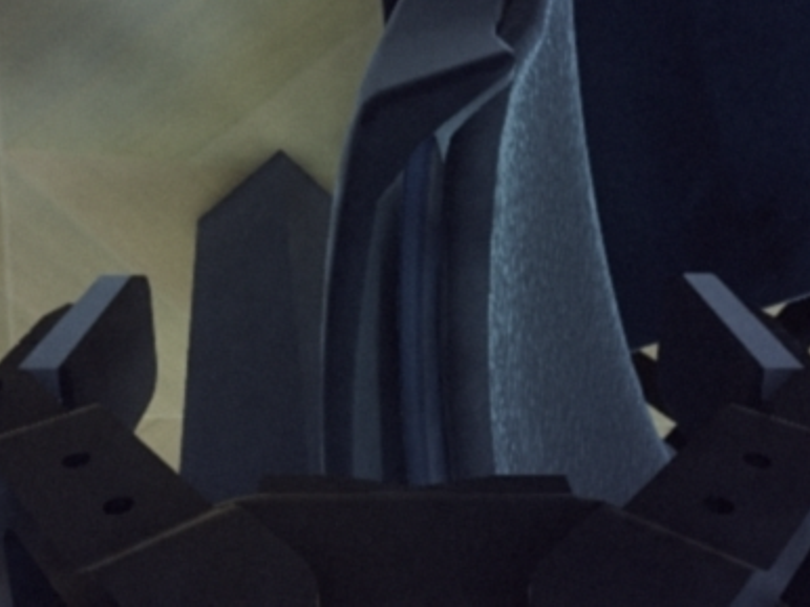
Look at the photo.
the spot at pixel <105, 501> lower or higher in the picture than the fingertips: lower
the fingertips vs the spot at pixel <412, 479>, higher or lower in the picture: higher
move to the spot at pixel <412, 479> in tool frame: right 0.2 cm, down 5.0 cm, forward 2.6 cm
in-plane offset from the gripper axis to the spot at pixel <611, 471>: right 9.6 cm, down 16.5 cm
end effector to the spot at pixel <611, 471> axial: 20.7 cm
